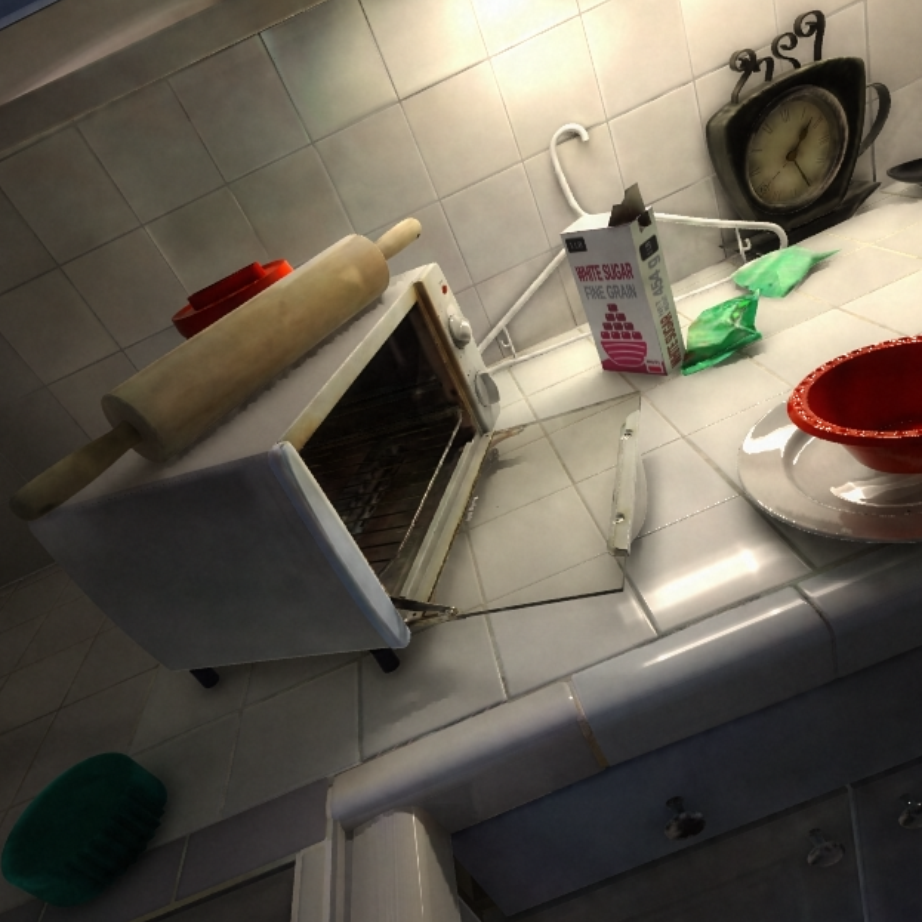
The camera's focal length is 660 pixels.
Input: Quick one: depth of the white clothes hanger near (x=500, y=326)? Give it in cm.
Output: 88.6 cm
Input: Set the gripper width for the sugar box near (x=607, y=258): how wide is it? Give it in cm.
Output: 10.3 cm
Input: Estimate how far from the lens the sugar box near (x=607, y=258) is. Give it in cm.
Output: 67.5 cm
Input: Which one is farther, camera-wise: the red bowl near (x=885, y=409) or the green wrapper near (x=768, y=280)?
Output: the green wrapper
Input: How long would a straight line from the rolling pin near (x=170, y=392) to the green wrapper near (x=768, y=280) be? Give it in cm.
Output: 67.1 cm
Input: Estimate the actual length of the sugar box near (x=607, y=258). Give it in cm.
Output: 17.6 cm
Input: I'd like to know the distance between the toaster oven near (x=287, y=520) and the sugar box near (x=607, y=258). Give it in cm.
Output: 44.3 cm
